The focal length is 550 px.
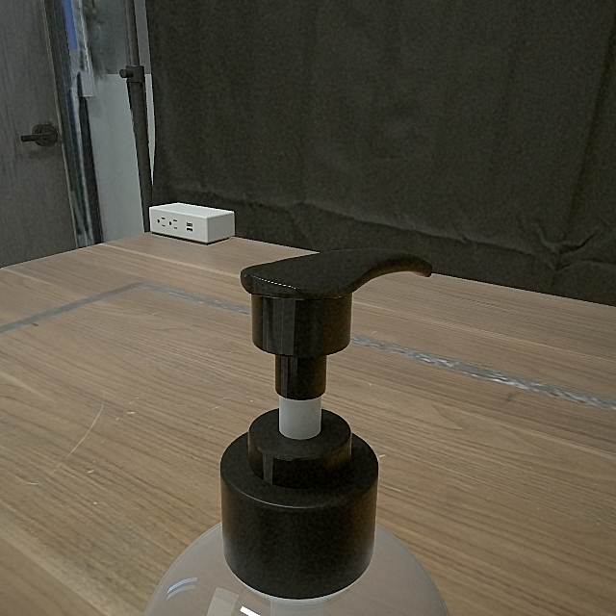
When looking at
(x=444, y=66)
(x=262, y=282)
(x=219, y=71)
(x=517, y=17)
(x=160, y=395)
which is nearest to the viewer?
(x=262, y=282)

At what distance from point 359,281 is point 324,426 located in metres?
0.031

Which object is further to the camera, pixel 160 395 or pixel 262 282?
pixel 160 395

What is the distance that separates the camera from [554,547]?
0.315 meters

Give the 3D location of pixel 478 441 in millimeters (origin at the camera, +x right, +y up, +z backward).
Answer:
(128, -100, -411)

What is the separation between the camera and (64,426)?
42.2 centimetres

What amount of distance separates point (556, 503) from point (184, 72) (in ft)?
2.928

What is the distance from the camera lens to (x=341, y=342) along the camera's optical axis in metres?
0.093

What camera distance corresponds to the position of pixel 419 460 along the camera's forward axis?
0.389m

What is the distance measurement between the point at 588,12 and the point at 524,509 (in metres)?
0.562

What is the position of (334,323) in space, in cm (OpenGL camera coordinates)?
(0.4, -0.3, -9.0)

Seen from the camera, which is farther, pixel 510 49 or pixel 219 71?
pixel 219 71

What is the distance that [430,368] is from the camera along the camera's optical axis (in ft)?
1.707

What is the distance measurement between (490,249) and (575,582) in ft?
1.719

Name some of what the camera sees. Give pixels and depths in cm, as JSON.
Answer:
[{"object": "white box", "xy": [192, 222], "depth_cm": 92.7}]

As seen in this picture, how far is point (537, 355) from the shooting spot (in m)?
0.548

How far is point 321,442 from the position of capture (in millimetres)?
99

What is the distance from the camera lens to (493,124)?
0.730 m
